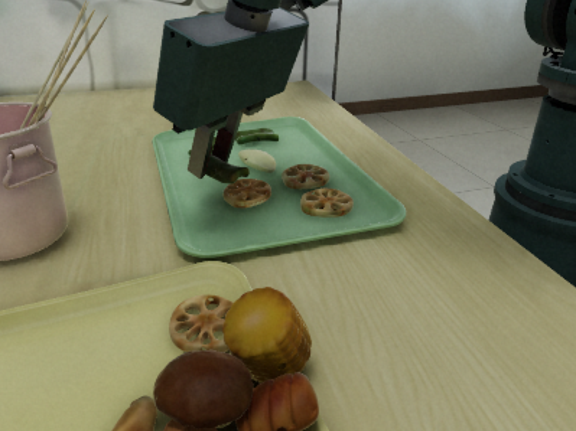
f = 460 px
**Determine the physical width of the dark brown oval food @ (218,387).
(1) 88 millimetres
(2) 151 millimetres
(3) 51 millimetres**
3

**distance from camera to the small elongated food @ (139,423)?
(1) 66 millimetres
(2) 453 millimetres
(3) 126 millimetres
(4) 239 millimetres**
4

